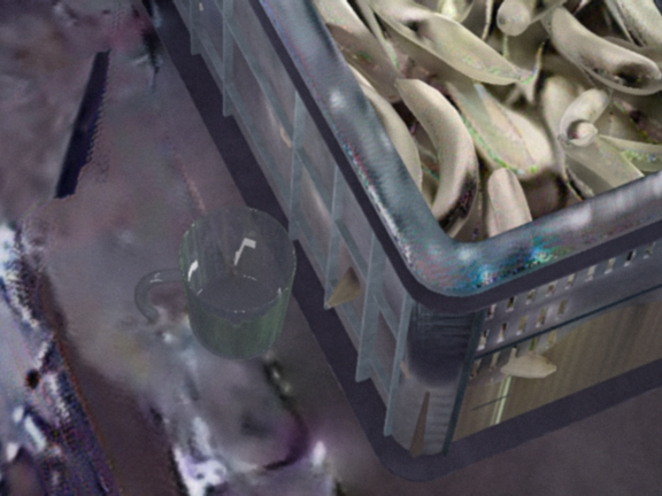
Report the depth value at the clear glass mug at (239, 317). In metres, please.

1.46 meters

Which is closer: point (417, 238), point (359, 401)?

Point (417, 238)

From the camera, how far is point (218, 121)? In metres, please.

1.61 meters

